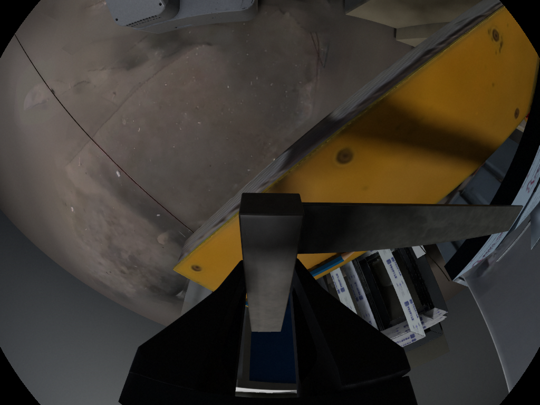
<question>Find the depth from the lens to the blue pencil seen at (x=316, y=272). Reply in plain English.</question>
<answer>The estimated depth of the blue pencil seen at (x=316, y=272) from the camera is 19.3 cm.</answer>
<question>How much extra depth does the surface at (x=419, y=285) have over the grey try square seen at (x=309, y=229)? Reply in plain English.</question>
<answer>How much farther the surface at (x=419, y=285) is than the grey try square seen at (x=309, y=229) from the camera: 108.3 cm.</answer>
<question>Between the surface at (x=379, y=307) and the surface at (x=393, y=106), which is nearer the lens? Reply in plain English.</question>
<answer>In this photo, of the surface at (x=393, y=106) and the surface at (x=379, y=307), the one closer to the camera is the surface at (x=393, y=106).</answer>
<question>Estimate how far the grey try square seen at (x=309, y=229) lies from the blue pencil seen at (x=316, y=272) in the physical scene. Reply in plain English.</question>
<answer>Taking depth into account, the blue pencil seen at (x=316, y=272) and the grey try square seen at (x=309, y=229) are 12.2 cm apart.</answer>
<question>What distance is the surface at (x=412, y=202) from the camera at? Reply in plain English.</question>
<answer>The surface at (x=412, y=202) appears at a camera distance of 15.2 cm.</answer>
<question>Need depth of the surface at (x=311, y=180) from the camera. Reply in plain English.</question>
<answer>From the viewpoint of this photo, the surface at (x=311, y=180) is 14.1 cm away.</answer>
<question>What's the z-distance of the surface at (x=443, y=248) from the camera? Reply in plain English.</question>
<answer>The image puts the surface at (x=443, y=248) at a depth of 73.0 cm.</answer>
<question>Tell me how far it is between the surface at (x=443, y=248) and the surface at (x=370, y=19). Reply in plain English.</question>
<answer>distance from the surface at (x=443, y=248) to the surface at (x=370, y=19) is roughly 109.8 cm</answer>
